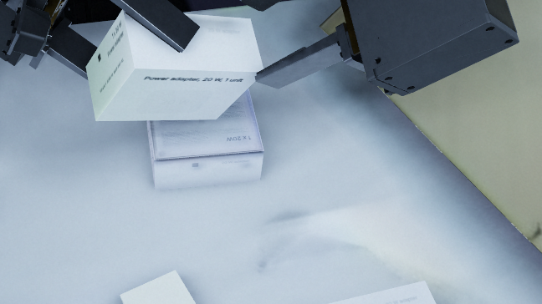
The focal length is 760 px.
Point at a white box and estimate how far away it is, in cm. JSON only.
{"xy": [129, 73], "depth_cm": 48.9}
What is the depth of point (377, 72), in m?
0.451
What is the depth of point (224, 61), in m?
0.522
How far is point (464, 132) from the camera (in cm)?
70.1
